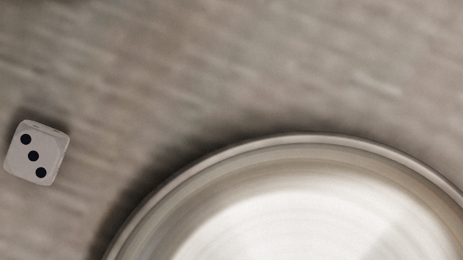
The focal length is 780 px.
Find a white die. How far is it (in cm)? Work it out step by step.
Pixel: (31, 153)
Opposite edges: (10, 143), (61, 162)
Span in the image = sqrt((61 - 10)**2 + (162 - 143)**2) = 54 px
Real span ~ 1.6 cm
Depth = focal length * real span / span in the image = 780 * 1.6 / 54 = 23.1 cm
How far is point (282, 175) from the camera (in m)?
0.251
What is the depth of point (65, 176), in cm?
25.5
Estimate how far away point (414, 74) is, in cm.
25.3
